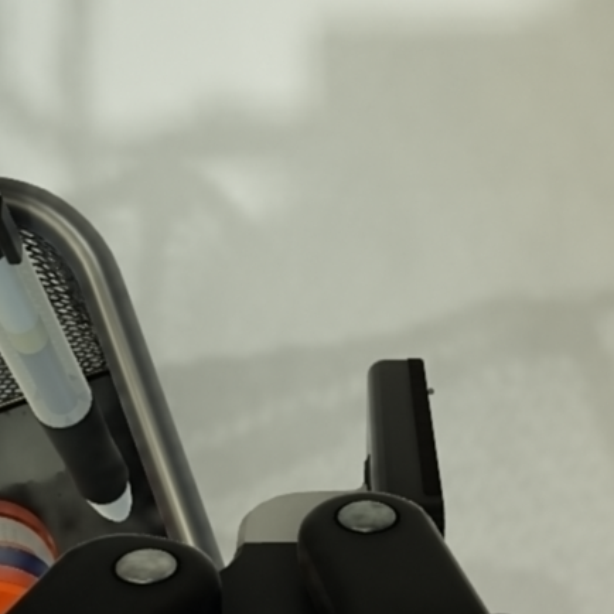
Query: What's the z-distance of the point at x=512, y=54 from the camera? (in cm)
Result: approximately 31.2 cm
Query: depth from camera for the point at x=593, y=188
(in cm)
Result: approximately 30.8 cm
Query: Next: depth of the point at x=328, y=125 minus depth of the point at x=382, y=512. (in cm)
Result: approximately 19.0 cm
Query: Please determine how far apart the point at x=512, y=54 and the point at x=382, y=512 are. (in cm)
Result: approximately 20.7 cm
